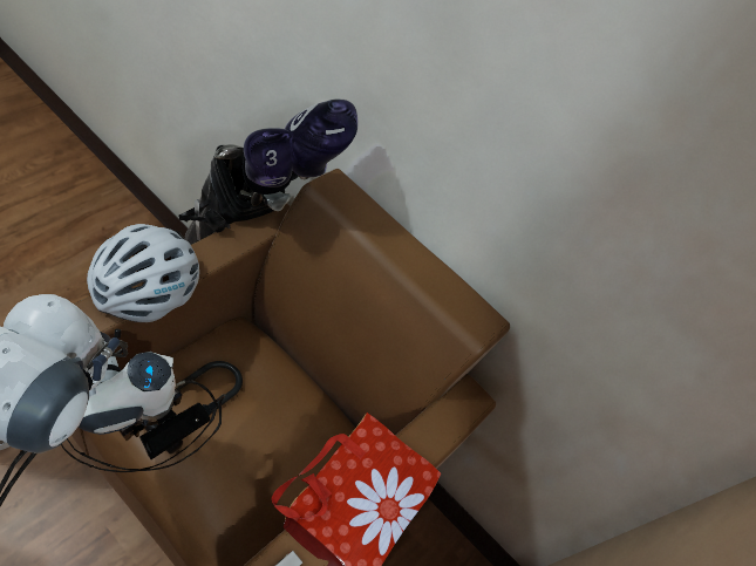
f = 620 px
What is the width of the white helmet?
The white helmet: about 0.22 m.
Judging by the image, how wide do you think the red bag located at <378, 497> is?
Probably around 0.29 m.
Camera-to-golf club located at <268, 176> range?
Approximately 1.23 m.
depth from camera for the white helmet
1.27 m.
